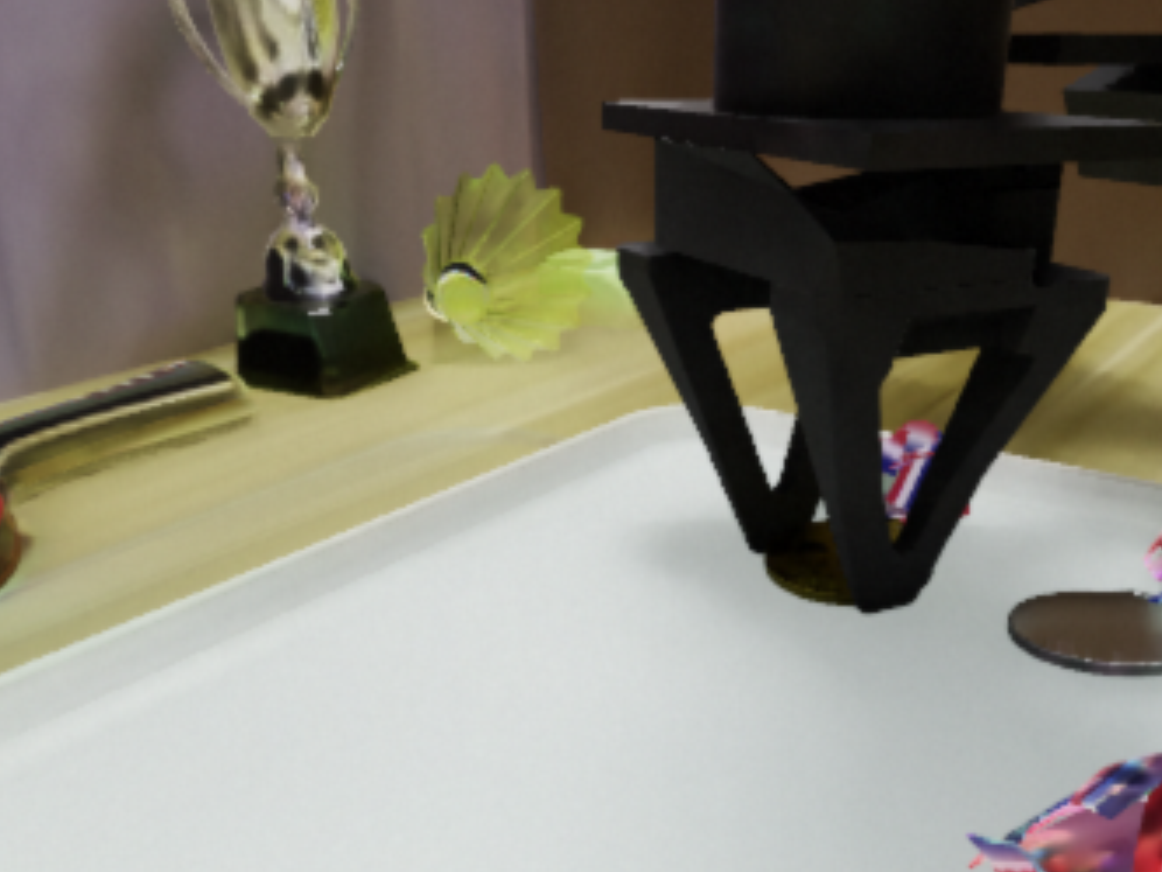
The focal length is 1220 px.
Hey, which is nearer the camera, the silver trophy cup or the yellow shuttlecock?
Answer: silver trophy cup
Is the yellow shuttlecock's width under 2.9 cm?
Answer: No
